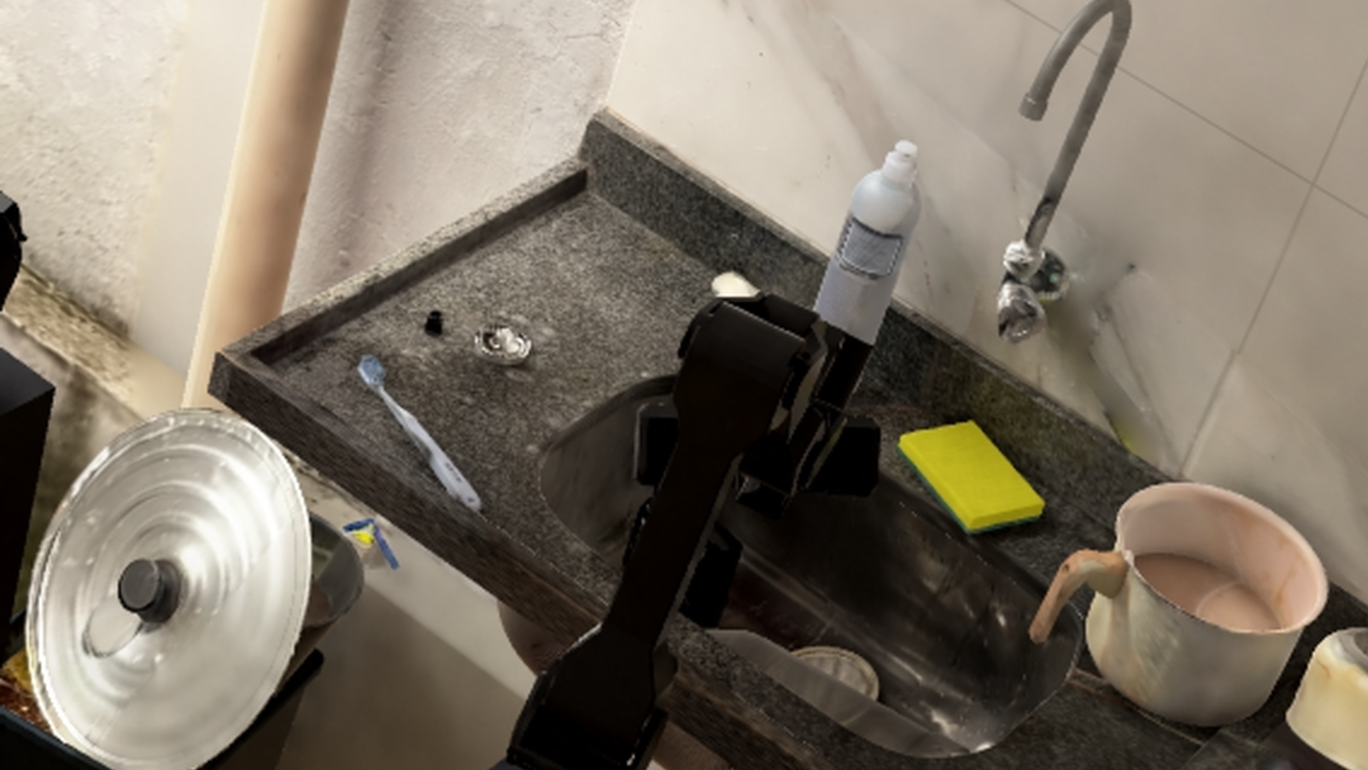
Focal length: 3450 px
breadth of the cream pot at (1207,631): 0.5 ft
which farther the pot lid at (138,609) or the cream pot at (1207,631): The pot lid
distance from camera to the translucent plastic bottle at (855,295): 9.1 ft
